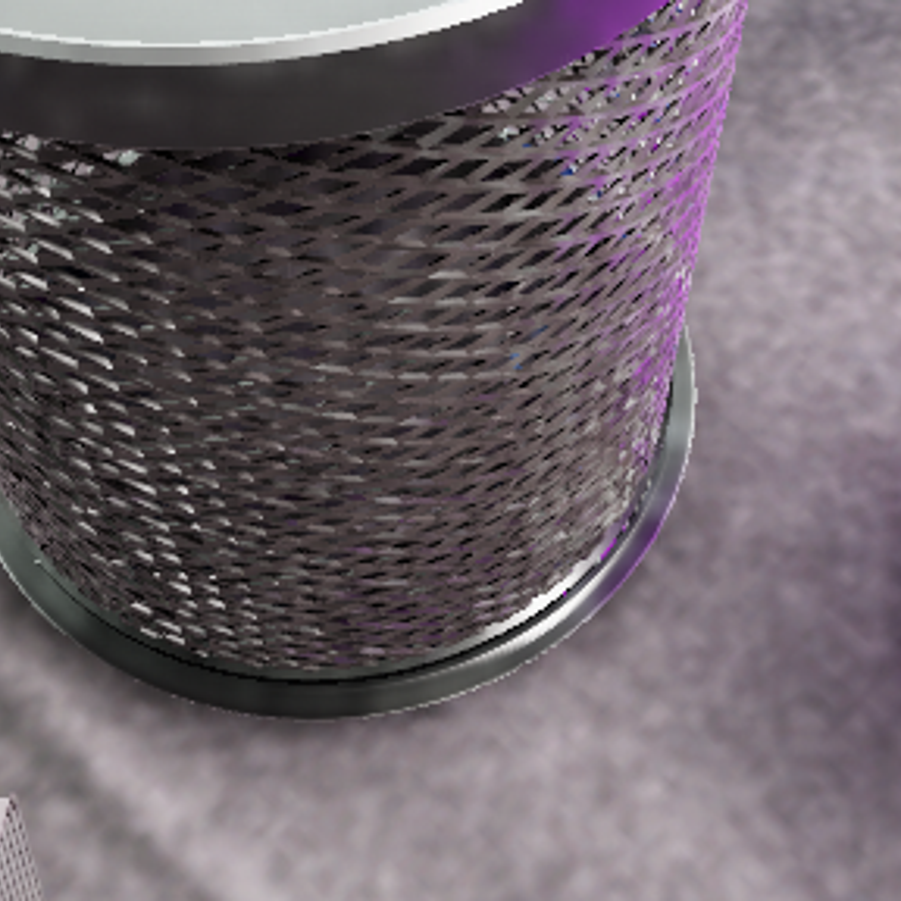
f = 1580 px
**Determine the axial distance between the fingertips and the surface at <151, 239>. In cm, please. Number only.**
1.1

**What lateral offset separates the surface at <151, 239> from the gripper's fingertips (cm)? Number only. Positive means right.**
-2.4

**Would you say the surface at <652, 580> is less than 14 cm from the gripper's fingertips?**
Yes.

